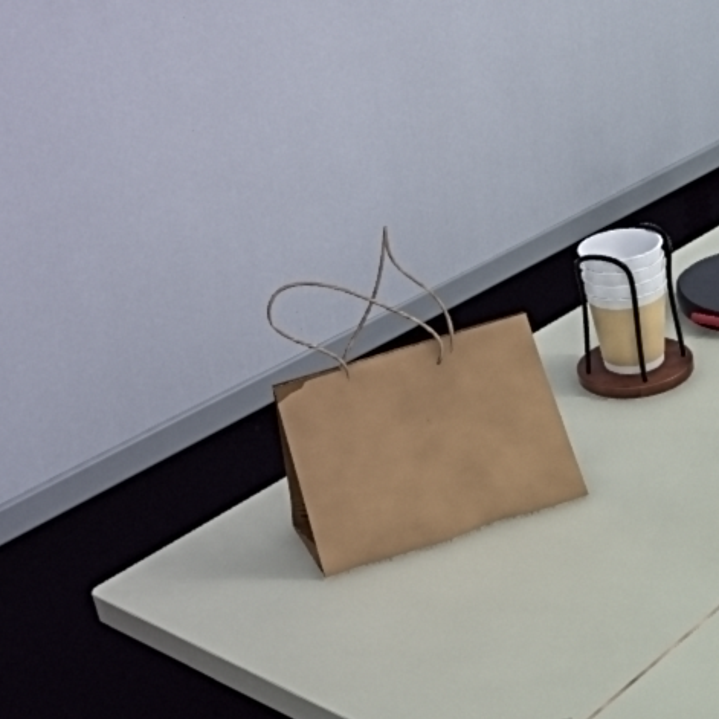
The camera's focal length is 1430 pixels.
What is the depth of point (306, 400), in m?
1.032
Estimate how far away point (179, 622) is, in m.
1.023
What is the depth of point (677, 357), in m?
1.273
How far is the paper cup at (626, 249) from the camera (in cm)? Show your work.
Real size ≈ 7.4 cm
Opposite edges: (577, 249), (659, 249)
Size in pixels = 659 − 577 = 82 px
Distance from the camera = focal length × real size / size in pixels = 1430 × 7.4 / 82 = 129.0 cm
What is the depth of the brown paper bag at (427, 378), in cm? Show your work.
Real size ≈ 20.1 cm
Opposite edges: (279, 427), (535, 344)
Size in pixels = √((535 − 279)² + (427 − 344)²) = 269 px
Distance from the camera = focal length × real size / size in pixels = 1430 × 20.1 / 269 = 106.9 cm
